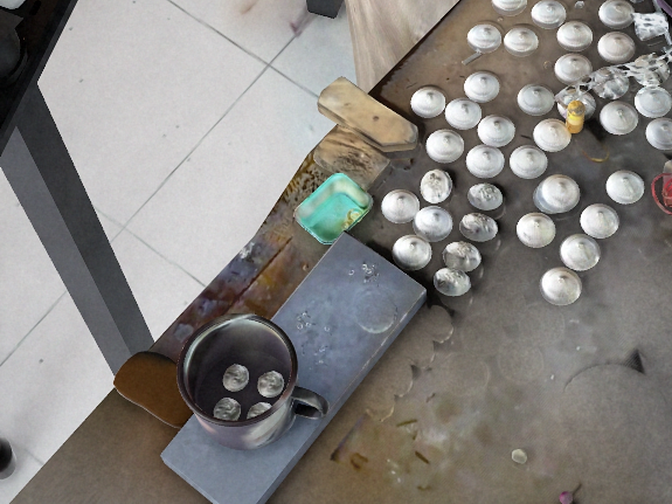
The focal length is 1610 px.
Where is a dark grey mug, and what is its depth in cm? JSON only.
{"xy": [265, 338], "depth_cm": 112.7}
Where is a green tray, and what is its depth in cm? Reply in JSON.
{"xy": [331, 200], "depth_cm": 122.5}
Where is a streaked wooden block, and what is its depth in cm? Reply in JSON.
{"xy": [343, 154], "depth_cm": 123.8}
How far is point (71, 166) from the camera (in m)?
1.47
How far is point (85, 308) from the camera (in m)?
1.70
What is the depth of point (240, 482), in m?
1.12
